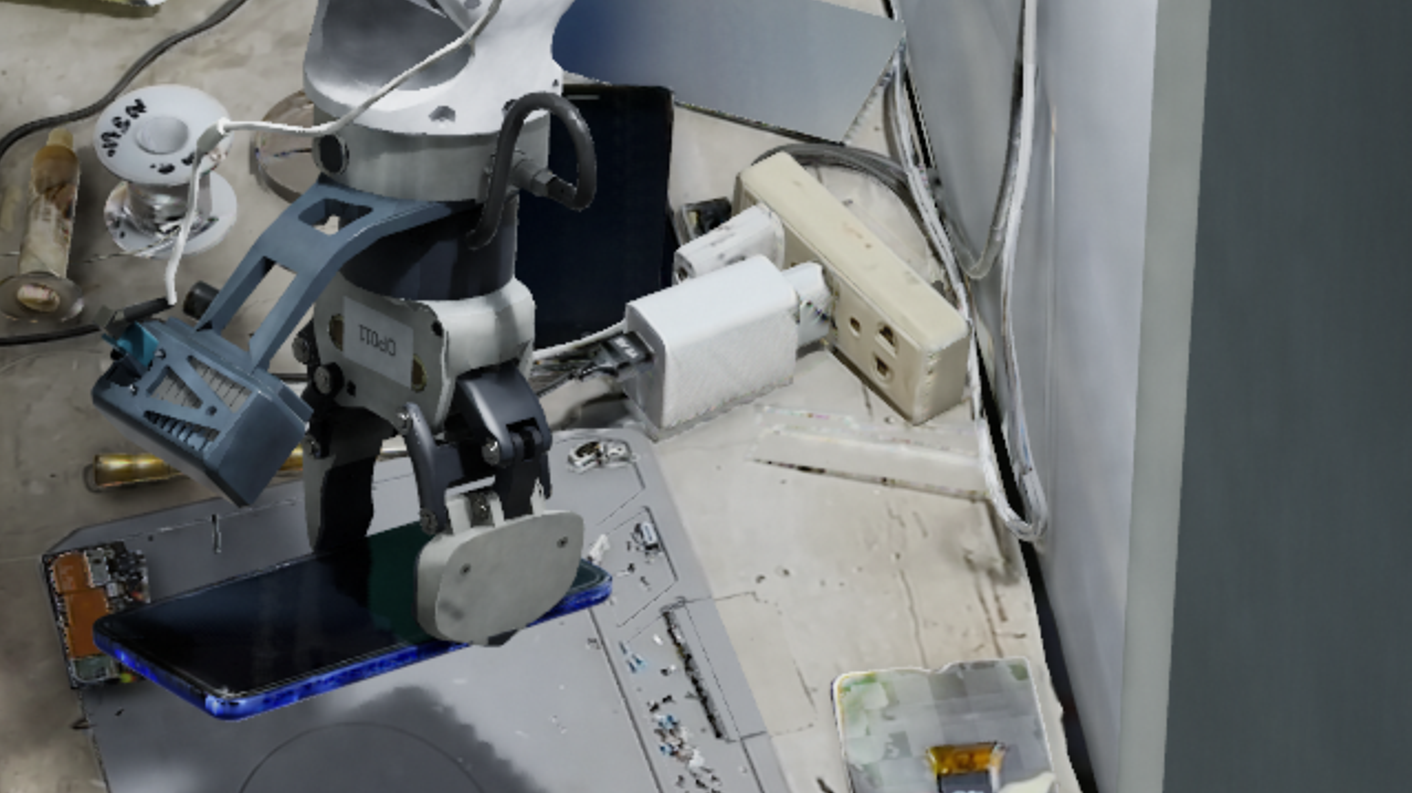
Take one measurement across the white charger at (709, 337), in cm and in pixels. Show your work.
True size ≈ 4.9 cm
Edges: (686, 280), (735, 399)
Size in the image = √((735 − 686)² + (399 − 280)²) = 129 px
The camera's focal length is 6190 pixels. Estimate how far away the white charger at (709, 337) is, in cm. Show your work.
Depth = focal length × true size / size in the image = 6190 × 4.9 / 129 = 235.1 cm
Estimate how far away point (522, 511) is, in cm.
197.8
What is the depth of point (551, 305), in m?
2.273
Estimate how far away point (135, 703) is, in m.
2.161
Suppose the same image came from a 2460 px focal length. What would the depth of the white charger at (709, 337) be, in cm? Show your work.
Depth = focal length × true size / size in the image = 2460 × 4.9 / 129 = 93.4 cm
